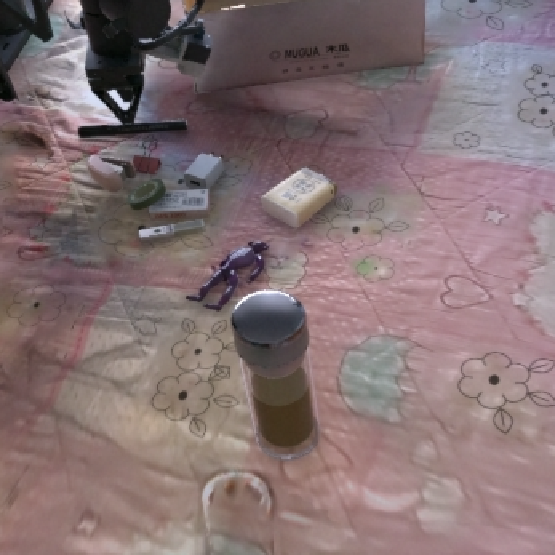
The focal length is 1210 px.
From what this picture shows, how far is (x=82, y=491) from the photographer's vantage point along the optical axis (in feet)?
3.799

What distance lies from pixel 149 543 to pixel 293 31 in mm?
727

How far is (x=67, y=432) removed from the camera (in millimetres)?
1214

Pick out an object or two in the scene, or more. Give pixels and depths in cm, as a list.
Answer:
- small capped bottle (282, 421): 111.8 cm
- cream tissue pack (291, 199): 140.8 cm
- pink quilt (58, 471): 117.9 cm

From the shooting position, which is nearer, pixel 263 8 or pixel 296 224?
pixel 296 224

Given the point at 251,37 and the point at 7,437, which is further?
the point at 251,37

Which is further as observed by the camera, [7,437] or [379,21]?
[379,21]

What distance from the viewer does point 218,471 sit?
1167 millimetres

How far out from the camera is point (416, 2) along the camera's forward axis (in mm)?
1556

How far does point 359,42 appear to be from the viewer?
158.2 centimetres

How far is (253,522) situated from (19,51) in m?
0.856

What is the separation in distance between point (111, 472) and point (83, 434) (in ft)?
0.193

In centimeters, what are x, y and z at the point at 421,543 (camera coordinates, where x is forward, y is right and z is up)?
(109.0, 13.1, -24.3)

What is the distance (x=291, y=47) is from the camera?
1573 millimetres

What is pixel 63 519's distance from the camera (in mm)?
1135

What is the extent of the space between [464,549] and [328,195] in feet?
1.634

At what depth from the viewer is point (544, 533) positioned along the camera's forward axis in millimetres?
1086

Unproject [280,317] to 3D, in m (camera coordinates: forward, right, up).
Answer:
(1.055, 0.003, -0.035)
